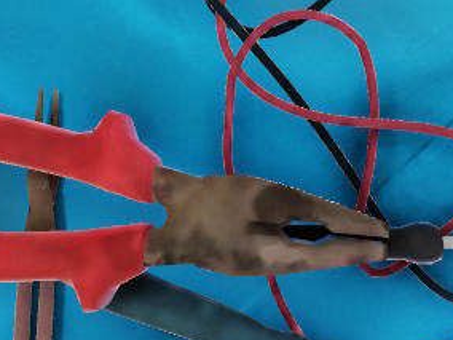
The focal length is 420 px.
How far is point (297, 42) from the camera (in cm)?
14.0
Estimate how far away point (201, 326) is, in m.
0.131
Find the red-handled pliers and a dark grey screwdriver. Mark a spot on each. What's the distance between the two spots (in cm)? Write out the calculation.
Red-handled pliers: pixel (200, 232), depth ≈ 11.7 cm
Dark grey screwdriver: pixel (257, 337), depth ≈ 13.4 cm
Gap across the image ≈ 4.1 cm
Depth gap = 13.4 − 11.7 = 1.7 cm
Straight-line distance = √(gap across the image² + depth gap²) = √(4.1² + 1.7²) = 4.4 cm
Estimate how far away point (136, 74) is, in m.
0.141
